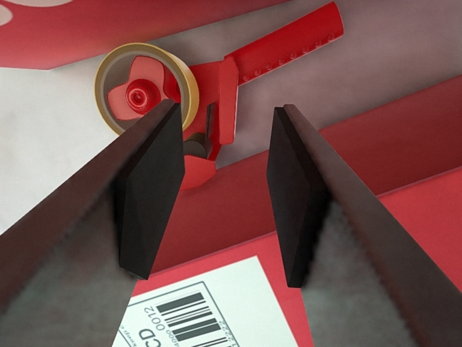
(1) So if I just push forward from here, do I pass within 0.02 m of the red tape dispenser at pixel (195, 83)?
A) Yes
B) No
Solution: B
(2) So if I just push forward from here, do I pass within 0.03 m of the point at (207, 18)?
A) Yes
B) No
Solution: B
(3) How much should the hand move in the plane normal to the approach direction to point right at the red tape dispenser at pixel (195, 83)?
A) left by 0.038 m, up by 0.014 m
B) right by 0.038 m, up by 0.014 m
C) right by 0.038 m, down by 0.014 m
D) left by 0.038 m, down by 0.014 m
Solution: D
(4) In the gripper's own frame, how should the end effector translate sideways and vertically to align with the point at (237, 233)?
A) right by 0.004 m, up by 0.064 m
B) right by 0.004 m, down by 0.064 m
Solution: B
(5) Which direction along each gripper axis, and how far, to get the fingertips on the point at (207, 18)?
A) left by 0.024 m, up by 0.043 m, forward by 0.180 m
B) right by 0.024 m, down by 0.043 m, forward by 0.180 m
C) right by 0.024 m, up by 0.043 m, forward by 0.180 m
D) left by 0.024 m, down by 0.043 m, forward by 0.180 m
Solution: A
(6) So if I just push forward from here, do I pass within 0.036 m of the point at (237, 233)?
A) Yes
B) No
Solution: B
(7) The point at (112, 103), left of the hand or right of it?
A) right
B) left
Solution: B
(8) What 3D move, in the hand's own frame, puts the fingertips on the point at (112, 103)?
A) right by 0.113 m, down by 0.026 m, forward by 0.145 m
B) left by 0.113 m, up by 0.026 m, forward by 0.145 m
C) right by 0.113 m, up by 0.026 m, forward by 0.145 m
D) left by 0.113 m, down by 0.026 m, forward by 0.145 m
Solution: D
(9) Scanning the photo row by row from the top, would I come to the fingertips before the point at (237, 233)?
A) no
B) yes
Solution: B
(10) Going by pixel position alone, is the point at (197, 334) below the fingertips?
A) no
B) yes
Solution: B
